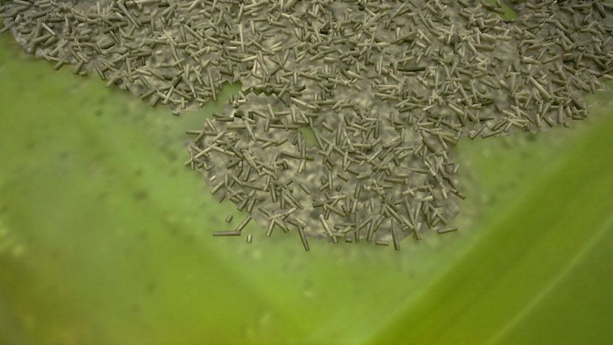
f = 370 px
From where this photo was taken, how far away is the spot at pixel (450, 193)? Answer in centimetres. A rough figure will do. ~14 cm
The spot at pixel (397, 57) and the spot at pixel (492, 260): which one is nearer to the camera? The spot at pixel (492, 260)
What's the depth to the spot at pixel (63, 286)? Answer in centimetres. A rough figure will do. ~12 cm
